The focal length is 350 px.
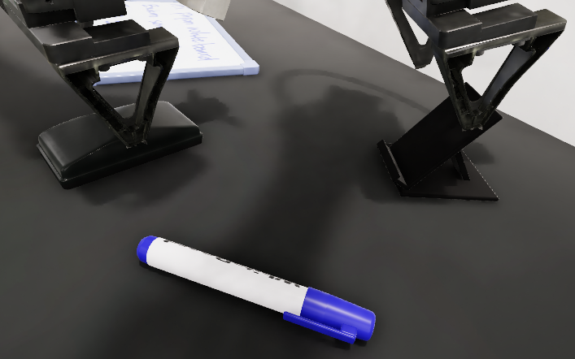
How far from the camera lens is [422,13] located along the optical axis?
19.5 cm

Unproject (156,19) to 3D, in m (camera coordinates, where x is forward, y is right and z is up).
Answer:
(0.525, -0.192, 0.236)

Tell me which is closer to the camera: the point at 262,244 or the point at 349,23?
the point at 262,244

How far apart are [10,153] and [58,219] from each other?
0.088 meters

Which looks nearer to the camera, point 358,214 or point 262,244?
point 262,244

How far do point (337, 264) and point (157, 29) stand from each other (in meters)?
0.175

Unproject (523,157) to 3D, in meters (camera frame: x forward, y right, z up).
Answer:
(0.352, 0.237, 0.022)

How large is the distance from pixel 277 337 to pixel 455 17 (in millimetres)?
190

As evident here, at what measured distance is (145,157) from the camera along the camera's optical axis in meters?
0.275

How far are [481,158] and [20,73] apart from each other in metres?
0.469

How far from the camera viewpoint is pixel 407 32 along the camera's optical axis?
29.1 centimetres

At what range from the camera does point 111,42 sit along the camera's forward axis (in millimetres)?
175

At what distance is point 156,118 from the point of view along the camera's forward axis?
28.6cm

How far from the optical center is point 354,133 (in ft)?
1.148

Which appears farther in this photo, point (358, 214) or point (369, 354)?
point (358, 214)

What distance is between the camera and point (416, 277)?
0.222 meters

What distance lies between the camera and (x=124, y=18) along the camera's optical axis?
51.1cm
